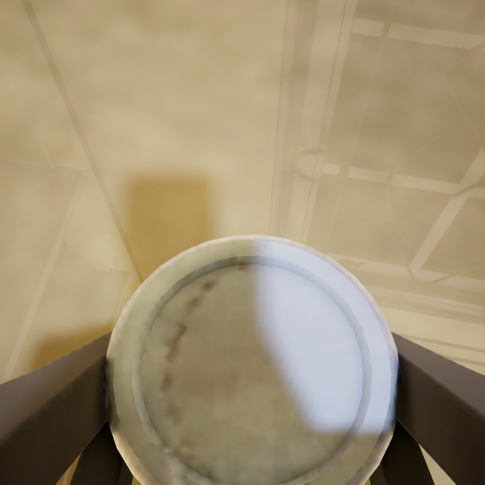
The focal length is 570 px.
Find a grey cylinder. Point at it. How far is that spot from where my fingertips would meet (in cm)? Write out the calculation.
Where the fingertips would meet: at (250, 354), depth: about 10.6 cm
Grey cylinder: at (303, 383), depth: about 7.6 cm
Forward = object depth - fingertip depth = 7.6 - 10.6 = -3.0 cm
Right of the fingertips: about 0.7 cm
Down from the fingertips: about -0.2 cm
Total distance = sqrt(forward^2 + right^2 + down^2) = sqrt((-3.0)^2 + 0.7^2 + (-0.2)^2) = 3.1 cm
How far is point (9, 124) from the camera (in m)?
0.20
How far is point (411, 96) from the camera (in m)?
0.20
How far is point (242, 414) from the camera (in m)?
0.07
